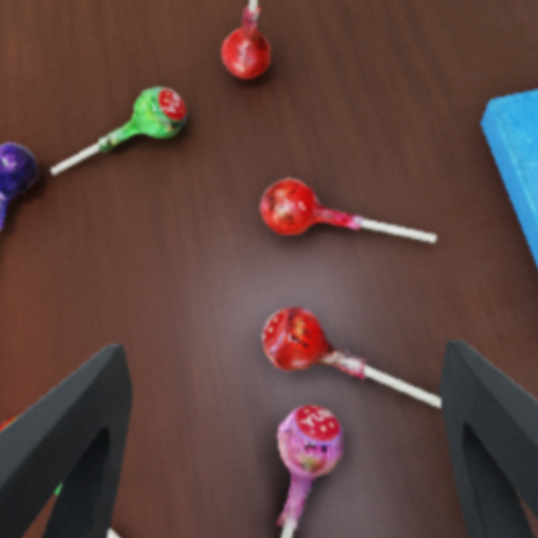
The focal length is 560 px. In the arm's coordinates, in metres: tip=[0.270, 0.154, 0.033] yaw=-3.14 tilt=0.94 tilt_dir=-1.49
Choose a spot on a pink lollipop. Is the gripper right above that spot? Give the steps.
Pink lollipop: pixel (320, 446)
Where the gripper would land: (322, 409)
Error right in the image ≈ -0.001 m
Error up in the image ≈ -0.013 m
Image right, in the arm's axes = (cos(yaw), sin(yaw)) = (cos(-3.14), sin(-3.14)) = (-1.000, -0.002)
Image up, in the arm's axes = (-sin(yaw), cos(yaw)) = (0.002, -1.000)
Move = error right · image right + error up · image up = -0.001 · (-1.000, -0.002) + (-0.013) · (0.002, -1.000) = (0.001, 0.013) m
New position = tip + move = (0.270, 0.154) + (0.001, 0.013) = (0.271, 0.167) m
Length of the move = √(0.001² + 0.013²) = 0.013 m
Lined up (within 0.02 m)? 0.013 < 0.02, so yes
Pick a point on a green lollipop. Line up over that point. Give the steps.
Green lollipop: pixel (153, 118)
Where the gripper would land: (322, 409)
Error right in the image ≈ -0.079 m
Error up in the image ≈ 0.138 m
Image right, in the arm's axes = (cos(yaw), sin(yaw)) = (cos(-3.14), sin(-3.14)) = (-1.000, -0.002)
Image up, in the arm's axes = (-sin(yaw), cos(yaw)) = (0.002, -1.000)
Move = error right · image right + error up · image up = -0.079 · (-1.000, -0.002) + 0.138 · (0.002, -1.000) = (0.079, -0.138) m
New position = tip + move = (0.270, 0.154) + (0.079, -0.138) = (0.349, 0.016) m
Length of the move = √(0.079² + (-0.138)²) = 0.159 m
Lined up before moving (within 0.02 m)? 0.159 ≥ 0.02, so no
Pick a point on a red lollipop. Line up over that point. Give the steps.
Red lollipop: pixel (248, 46)
Where the gripper would land: (322, 409)
Error right in the image ≈ -0.031 m
Error up in the image ≈ 0.175 m
Image right, in the arm's axes = (cos(yaw), sin(yaw)) = (cos(-3.14), sin(-3.14)) = (-1.000, -0.002)
Image up, in the arm's axes = (-sin(yaw), cos(yaw)) = (0.002, -1.000)
Move = error right · image right + error up · image up = -0.031 · (-1.000, -0.002) + 0.175 · (0.002, -1.000) = (0.031, -0.175) m
New position = tip + move = (0.270, 0.154) + (0.031, -0.175) = (0.301, -0.021) m
Length of the move = √(0.031² + (-0.175)²) = 0.178 m
Lined up before moving (within 0.02 m)? 0.178 ≥ 0.02, so no
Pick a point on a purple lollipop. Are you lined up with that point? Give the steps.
Purple lollipop: pixel (11, 174)
Where the gripper would land: (322, 409)
Error right in the image ≈ -0.151 m
Error up in the image ≈ 0.113 m
Image right, in the arm's axes = (cos(yaw), sin(yaw)) = (cos(-3.14), sin(-3.14)) = (-1.000, -0.002)
Image up, in the arm's axes = (-sin(yaw), cos(yaw)) = (0.002, -1.000)
Move = error right · image right + error up · image up = -0.151 · (-1.000, -0.002) + 0.113 · (0.002, -1.000) = (0.151, -0.113) m
New position = tip + move = (0.270, 0.154) + (0.151, -0.113) = (0.421, 0.041) m
Length of the move = √(0.151² + (-0.113)²) = 0.189 m
Lined up (within 0.02 m)? 0.189 ≥ 0.02, so no
